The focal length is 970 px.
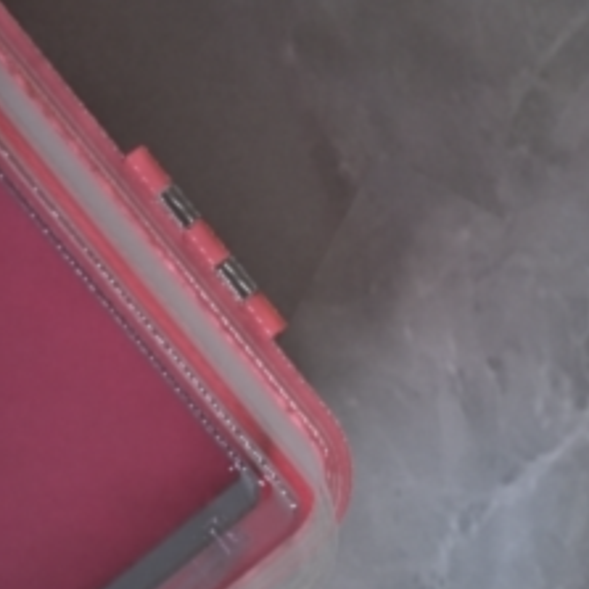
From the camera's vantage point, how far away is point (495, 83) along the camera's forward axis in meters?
0.269

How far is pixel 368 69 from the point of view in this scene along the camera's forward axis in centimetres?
26.5

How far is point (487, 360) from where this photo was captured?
26.9 centimetres

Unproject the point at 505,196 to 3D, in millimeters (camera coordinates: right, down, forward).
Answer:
(58, -26, 269)

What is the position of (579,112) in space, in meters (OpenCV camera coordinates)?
(0.077, -0.049, 0.271)

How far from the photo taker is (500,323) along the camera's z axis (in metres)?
0.269

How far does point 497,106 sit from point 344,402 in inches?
3.55

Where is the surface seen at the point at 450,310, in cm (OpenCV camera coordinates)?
(4.3, 0.5, 26.8)

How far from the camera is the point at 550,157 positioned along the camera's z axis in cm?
27.1

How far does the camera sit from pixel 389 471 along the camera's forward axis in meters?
0.266

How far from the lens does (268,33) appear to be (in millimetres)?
262

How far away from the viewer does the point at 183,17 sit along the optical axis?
0.260m

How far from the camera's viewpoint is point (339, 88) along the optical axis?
26.4 cm
